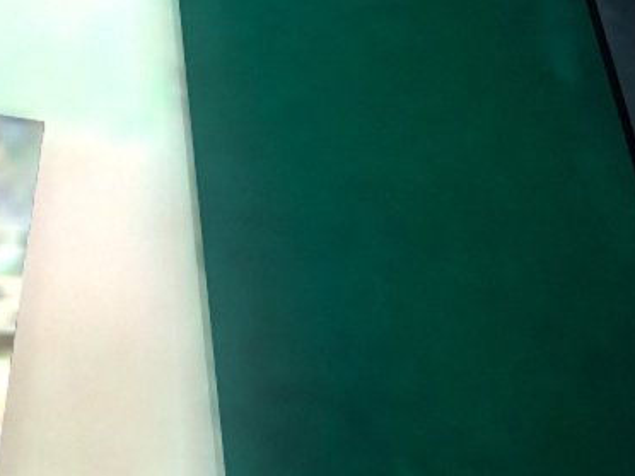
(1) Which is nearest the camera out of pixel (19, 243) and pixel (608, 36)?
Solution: Pixel (19, 243).
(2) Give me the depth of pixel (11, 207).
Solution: Roughly 194 mm.
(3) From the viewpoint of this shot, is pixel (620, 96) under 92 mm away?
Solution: No.
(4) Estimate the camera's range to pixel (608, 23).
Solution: Roughly 221 mm.
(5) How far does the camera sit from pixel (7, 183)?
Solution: Roughly 196 mm.
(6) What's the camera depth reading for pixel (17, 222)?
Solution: Roughly 193 mm.
